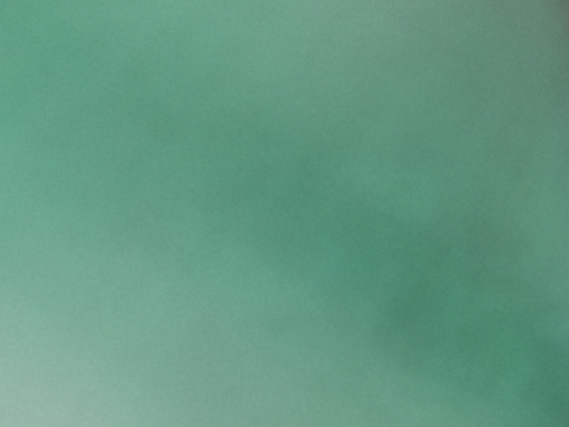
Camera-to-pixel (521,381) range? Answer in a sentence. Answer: I'd say 0.162 metres.
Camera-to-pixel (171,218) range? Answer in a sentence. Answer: I'd say 0.169 metres.
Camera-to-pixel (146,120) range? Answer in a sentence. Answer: I'd say 0.176 metres.
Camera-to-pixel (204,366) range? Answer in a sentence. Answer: I'd say 0.159 metres.
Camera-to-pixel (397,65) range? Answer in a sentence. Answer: I'd say 0.183 metres.
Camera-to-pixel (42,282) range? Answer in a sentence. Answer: I'd say 0.163 metres.
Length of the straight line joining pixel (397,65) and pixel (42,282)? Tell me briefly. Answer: ~0.069 metres
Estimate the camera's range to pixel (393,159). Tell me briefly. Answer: About 0.176 metres.
